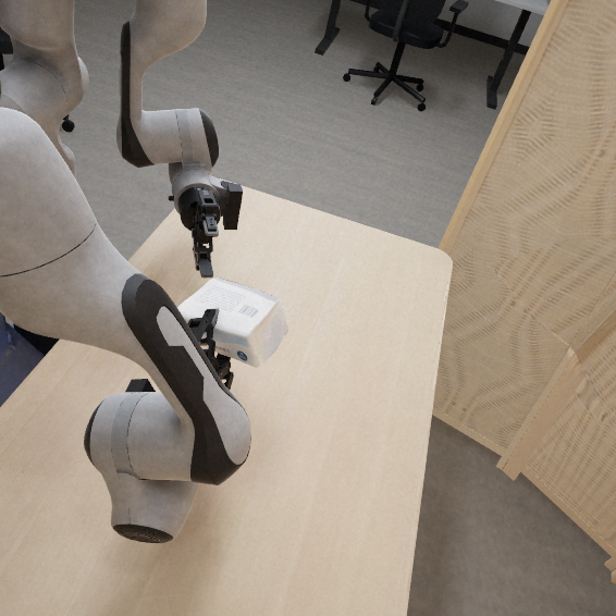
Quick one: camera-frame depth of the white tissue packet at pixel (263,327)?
about 85.5 centimetres
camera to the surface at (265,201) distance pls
about 149.8 centimetres
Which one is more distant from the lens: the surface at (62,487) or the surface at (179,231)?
the surface at (179,231)
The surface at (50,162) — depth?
about 45.2 centimetres
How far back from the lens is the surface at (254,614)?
about 77.7 centimetres
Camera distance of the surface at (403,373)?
about 115.7 centimetres
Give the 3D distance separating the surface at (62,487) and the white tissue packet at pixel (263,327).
about 37.7 centimetres
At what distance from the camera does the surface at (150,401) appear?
about 62.8 centimetres
